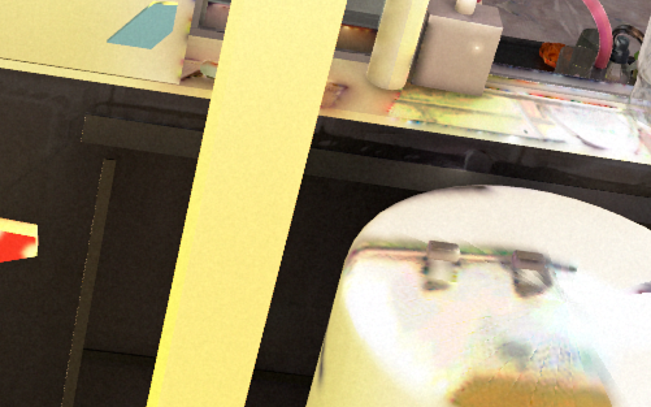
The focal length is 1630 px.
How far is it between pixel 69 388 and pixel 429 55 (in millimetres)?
931

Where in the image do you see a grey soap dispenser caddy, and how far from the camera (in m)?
(454, 64), 2.407 m

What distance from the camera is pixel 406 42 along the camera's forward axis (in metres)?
2.35

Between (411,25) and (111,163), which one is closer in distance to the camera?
(411,25)

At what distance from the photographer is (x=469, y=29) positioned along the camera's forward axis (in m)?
2.37

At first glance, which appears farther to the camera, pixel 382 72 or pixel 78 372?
pixel 78 372

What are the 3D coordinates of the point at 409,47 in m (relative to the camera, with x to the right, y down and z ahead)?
(0.123, -0.227, 2.360)

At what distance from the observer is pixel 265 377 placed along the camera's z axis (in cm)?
287.6

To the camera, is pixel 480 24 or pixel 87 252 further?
pixel 87 252

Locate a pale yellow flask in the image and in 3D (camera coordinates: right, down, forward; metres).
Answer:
(394, 30), at (0.099, -0.249, 2.340)

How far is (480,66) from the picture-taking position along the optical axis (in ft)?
7.91

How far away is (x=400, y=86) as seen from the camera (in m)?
2.40

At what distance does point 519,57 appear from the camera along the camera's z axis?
3112 mm

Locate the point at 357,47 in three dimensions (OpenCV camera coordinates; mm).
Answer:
(49, -236, 2463)

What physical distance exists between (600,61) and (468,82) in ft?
0.95

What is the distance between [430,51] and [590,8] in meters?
0.33

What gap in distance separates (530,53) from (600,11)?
0.58 metres

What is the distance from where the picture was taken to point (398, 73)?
238.0cm

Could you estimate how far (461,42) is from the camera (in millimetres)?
2386
